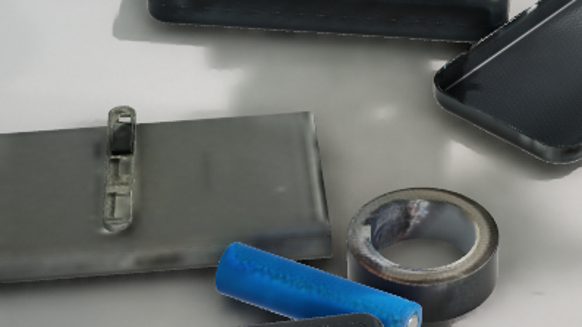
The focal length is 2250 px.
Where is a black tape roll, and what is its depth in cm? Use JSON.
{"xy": [458, 283], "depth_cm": 73.2}
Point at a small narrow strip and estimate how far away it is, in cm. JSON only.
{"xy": [119, 184], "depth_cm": 77.5}
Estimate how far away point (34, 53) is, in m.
0.865
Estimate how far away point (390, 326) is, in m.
0.716
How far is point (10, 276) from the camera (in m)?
0.750
